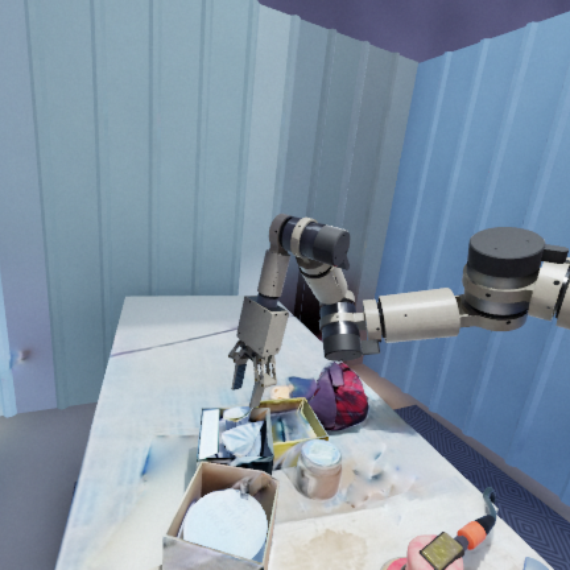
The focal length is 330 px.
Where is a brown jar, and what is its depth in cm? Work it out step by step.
Location: (323, 492)
Edge pixels: (295, 475), (338, 486)
Span in pixels = √((338 - 295)² + (486 - 475)²) = 44 px
Real span ≈ 8.2 cm
Distance = focal length × real span / span in pixels = 330 × 8.2 / 44 = 61.5 cm
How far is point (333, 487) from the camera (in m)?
0.607
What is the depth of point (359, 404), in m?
0.872
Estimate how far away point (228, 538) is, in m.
0.441
